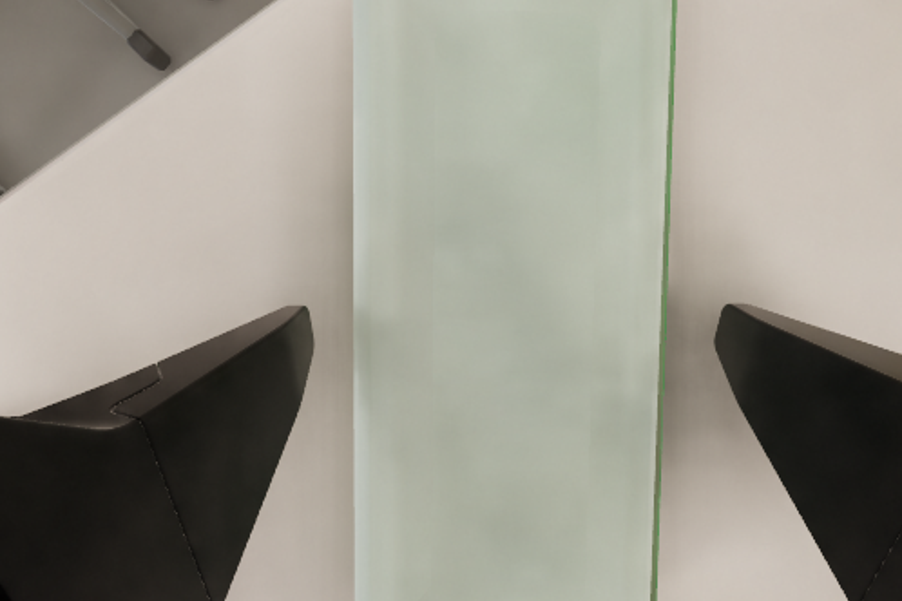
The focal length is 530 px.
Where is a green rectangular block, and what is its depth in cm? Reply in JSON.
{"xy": [484, 540], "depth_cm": 10.6}
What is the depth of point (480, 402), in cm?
10.4
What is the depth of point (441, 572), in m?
0.11
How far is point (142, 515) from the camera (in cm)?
6.1
